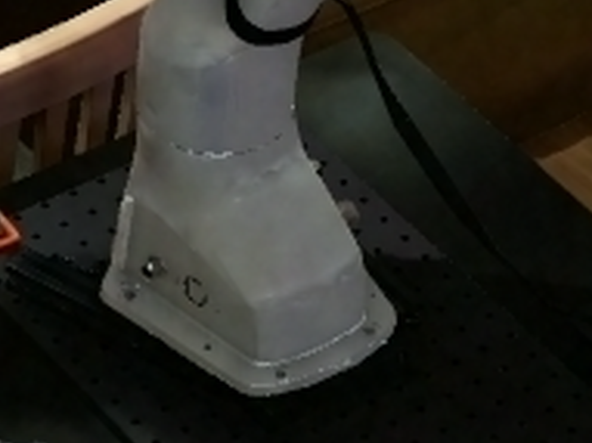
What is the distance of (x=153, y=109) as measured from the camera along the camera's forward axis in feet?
9.900

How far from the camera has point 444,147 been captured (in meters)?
3.332

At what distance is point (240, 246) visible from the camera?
3028 millimetres

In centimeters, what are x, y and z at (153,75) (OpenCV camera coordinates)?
(-9.9, -10.1, 300.0)

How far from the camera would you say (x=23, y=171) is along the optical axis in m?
3.773

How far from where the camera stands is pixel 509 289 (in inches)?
126.51

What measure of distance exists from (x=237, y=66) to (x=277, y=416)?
263mm

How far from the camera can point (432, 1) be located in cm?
425.9

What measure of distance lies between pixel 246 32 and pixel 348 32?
4.143ft

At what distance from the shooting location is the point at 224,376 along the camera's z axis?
3046 mm

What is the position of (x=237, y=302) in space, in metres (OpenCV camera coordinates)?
(-0.041, 0.056, 3.031)

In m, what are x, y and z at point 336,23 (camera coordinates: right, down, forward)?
(0.039, -0.192, 4.197)

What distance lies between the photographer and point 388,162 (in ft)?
10.877

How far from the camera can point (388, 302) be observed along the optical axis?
3108 millimetres
